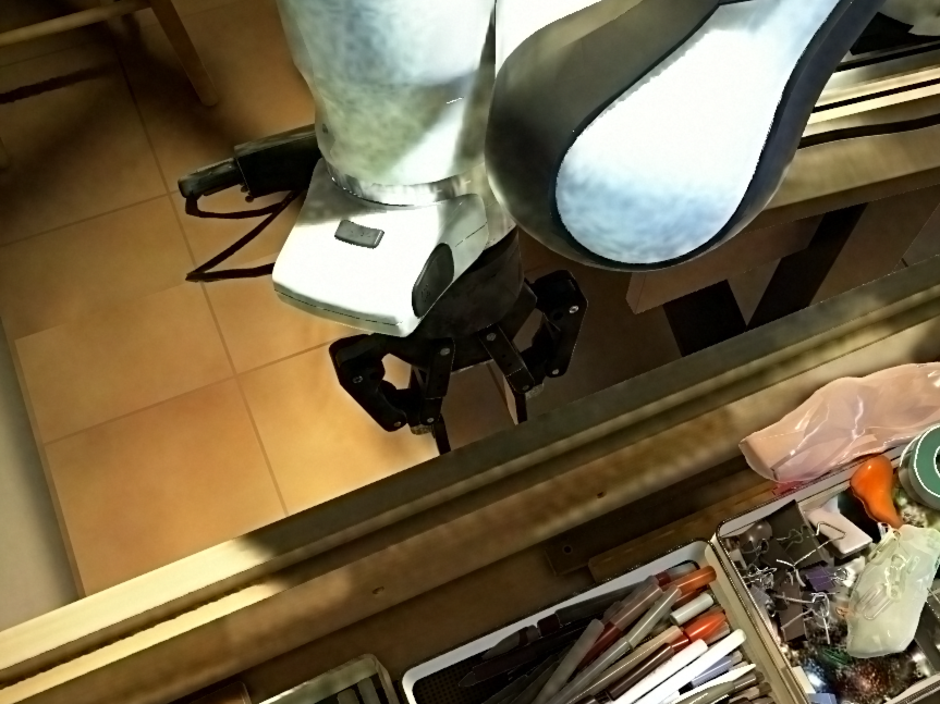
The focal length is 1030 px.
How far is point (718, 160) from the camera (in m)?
0.315
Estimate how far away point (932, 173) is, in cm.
83.7
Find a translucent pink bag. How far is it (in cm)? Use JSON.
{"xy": [841, 427], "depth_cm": 69.2}
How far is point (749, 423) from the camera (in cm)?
69.9
